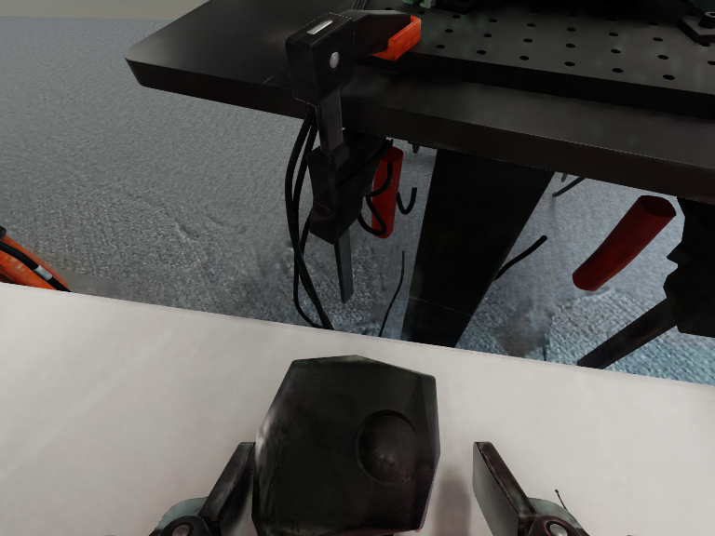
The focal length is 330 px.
The TCP must translate sideways to align with the spot at (686, 178), by 6 inches right.
In this image, the spot at (683, 297) sits on the gripper's right.
The spot at (683, 297) lies ahead of the gripper tips, along the gripper axis, by 2 inches.
